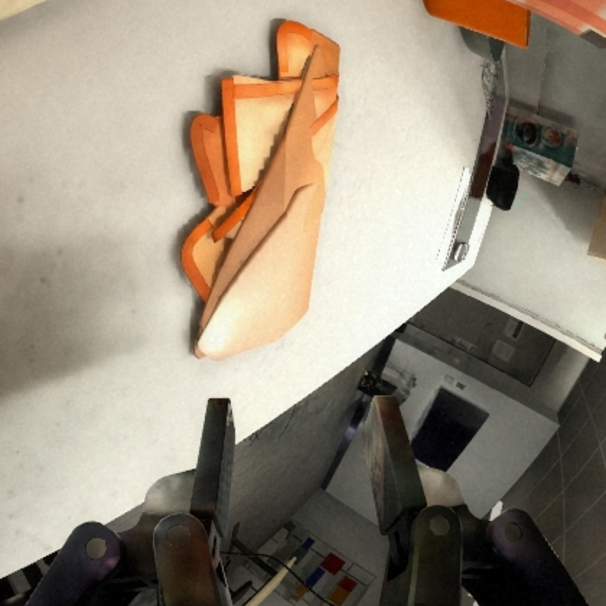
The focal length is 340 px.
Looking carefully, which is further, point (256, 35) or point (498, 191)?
point (498, 191)

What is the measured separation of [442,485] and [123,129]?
0.426 ft

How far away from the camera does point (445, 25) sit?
0.224m

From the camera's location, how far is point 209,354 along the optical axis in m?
0.139

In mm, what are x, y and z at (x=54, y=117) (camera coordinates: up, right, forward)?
(49, -61, 60)

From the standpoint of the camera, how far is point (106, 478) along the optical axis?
0.393 feet

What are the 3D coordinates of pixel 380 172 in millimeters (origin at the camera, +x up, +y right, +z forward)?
(93, 56, 225)

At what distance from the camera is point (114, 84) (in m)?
0.069

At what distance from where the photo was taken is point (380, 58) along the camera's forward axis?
0.166m

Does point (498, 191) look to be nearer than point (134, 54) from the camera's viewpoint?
No

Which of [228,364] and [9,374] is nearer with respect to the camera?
[9,374]

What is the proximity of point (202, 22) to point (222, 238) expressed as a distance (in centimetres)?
8.1

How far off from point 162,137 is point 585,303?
180.6cm

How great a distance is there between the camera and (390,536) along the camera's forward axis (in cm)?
7.3

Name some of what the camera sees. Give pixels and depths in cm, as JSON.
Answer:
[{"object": "peach cloth", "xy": [238, 287], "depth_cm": 13.5}, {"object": "small black block", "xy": [505, 166], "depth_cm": 84.9}, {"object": "white panel", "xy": [572, 341], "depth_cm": 128.0}]

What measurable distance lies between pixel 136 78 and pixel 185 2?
0.102 feet

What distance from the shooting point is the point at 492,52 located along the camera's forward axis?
313 mm

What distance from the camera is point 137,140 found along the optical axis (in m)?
0.083
